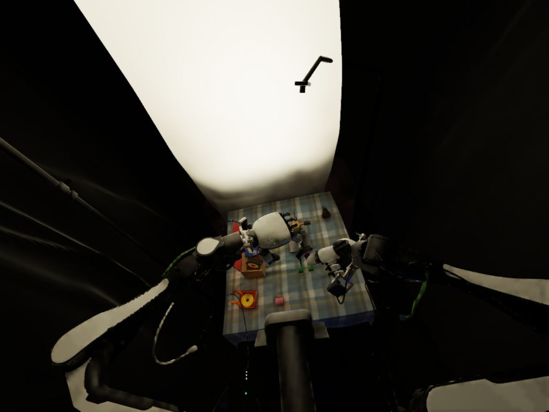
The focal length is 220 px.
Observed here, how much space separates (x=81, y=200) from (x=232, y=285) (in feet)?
1.751

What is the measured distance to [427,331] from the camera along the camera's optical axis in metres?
1.265

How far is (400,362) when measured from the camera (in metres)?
1.206

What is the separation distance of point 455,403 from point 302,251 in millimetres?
426

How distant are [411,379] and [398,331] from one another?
0.217 m

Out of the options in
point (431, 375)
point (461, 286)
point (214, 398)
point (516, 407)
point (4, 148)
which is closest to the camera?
point (516, 407)

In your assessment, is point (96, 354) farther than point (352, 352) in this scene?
No

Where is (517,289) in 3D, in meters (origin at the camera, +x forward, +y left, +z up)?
(0.362, -0.391, -0.134)

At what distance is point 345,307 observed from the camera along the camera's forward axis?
73.6cm

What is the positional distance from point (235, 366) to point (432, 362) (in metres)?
1.081

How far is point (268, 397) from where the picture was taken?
3.990ft

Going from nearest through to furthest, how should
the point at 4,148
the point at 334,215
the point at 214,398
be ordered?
1. the point at 4,148
2. the point at 334,215
3. the point at 214,398

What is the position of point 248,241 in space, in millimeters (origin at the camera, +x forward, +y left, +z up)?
(542, 63, -85)

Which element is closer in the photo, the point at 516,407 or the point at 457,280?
the point at 516,407

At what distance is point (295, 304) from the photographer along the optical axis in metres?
0.768

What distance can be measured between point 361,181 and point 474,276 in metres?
0.909

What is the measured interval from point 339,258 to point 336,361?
3.045ft

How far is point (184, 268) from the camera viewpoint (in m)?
0.521

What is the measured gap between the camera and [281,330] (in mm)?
281

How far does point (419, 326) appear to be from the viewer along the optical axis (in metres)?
1.287

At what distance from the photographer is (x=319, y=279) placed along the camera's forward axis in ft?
2.638

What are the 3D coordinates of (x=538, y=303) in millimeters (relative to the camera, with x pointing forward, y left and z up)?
(338, -396, -147)

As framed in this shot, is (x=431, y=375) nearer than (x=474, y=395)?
No
